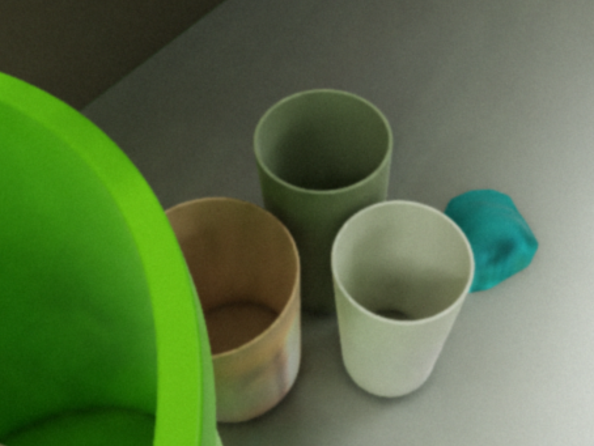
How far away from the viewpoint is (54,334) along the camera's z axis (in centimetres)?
39.1

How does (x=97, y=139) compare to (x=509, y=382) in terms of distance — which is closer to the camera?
(x=97, y=139)

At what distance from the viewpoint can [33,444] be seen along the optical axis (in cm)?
47.6

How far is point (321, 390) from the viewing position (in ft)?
1.604

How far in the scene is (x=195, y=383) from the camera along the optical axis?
15.6 cm

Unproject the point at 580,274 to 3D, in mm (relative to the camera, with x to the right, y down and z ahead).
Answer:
(247, 45, 529)

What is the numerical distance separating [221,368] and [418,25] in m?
0.509

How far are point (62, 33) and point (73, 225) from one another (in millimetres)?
414

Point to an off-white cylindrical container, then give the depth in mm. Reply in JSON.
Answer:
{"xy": [395, 349], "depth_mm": 389}

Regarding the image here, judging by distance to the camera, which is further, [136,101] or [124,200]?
[136,101]

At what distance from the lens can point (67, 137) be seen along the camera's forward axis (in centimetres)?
20.4

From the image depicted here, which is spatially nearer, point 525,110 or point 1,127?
point 1,127

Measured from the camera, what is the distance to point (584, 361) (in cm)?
48.6

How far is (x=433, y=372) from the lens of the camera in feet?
1.609

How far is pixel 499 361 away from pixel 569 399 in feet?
0.191

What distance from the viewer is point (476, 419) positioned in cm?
46.8

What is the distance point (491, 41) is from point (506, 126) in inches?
5.29

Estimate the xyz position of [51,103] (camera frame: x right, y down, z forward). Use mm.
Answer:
(-81, -40, 213)
